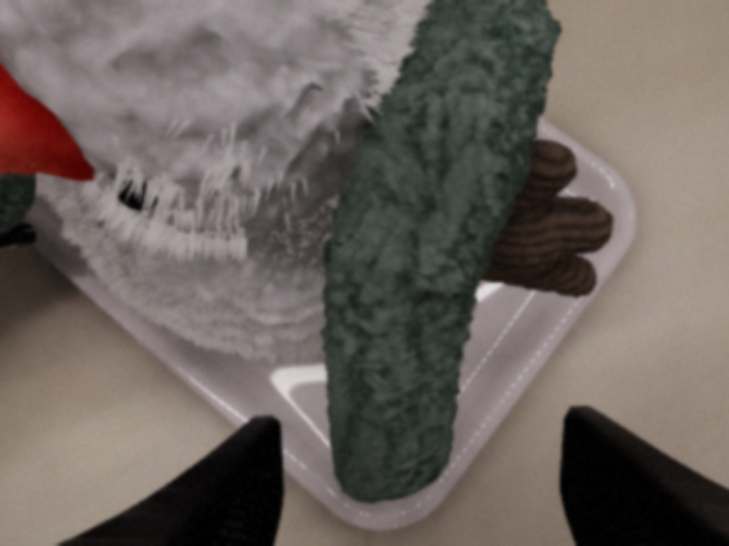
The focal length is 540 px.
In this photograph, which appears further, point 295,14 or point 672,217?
point 672,217

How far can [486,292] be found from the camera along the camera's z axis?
24.5cm

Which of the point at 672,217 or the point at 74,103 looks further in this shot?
the point at 672,217

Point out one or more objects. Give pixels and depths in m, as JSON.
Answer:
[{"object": "green scarf", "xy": [462, 173], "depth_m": 0.099}]

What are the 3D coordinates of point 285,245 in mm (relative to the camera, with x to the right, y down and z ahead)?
(-22, -8, 155)

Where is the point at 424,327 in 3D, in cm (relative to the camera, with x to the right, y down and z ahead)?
(1.3, 1.2, 11.6)

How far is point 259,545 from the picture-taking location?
4.19 inches

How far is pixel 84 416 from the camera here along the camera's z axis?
0.24 m

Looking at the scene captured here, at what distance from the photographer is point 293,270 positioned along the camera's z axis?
15.8 cm

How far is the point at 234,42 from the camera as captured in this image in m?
0.09

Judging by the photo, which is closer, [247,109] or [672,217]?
[247,109]

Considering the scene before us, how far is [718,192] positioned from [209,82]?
0.27 meters

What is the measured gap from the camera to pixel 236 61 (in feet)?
0.29

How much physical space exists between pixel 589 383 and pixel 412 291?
16.4 centimetres

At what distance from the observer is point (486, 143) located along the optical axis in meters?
0.10

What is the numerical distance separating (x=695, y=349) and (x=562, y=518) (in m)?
0.10

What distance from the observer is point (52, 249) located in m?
0.25

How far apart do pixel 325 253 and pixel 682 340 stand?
20.3 cm
